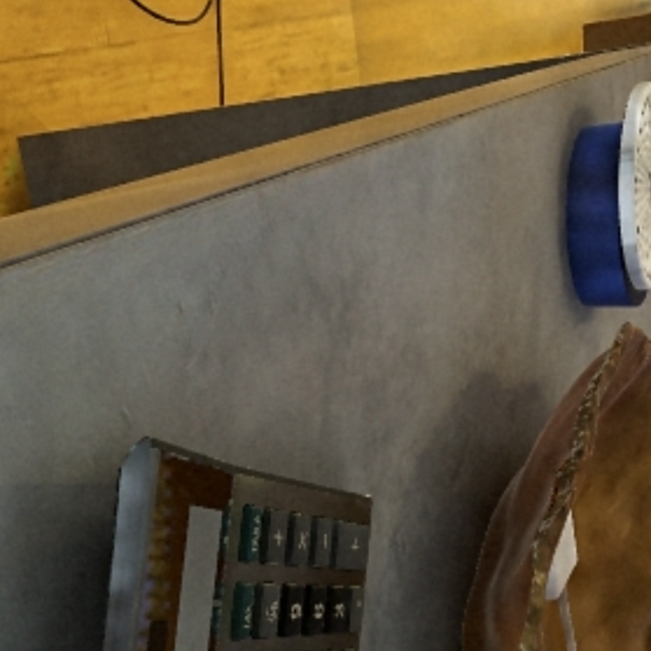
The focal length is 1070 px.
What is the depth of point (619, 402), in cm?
48.1
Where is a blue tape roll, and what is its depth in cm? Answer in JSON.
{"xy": [586, 171], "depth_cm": 52.2}
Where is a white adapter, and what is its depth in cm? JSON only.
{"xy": [558, 582], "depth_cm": 45.3}
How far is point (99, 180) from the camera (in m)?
1.260
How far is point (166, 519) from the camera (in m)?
0.201
